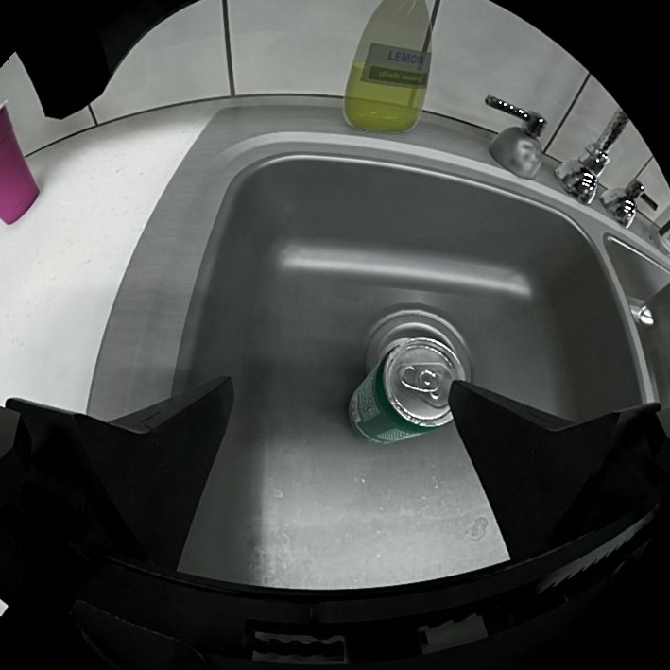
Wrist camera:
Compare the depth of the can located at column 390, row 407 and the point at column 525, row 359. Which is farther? The point at column 525, row 359
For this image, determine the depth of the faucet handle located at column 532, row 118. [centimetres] Around 17.9 cm
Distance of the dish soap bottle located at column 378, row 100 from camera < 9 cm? Nope
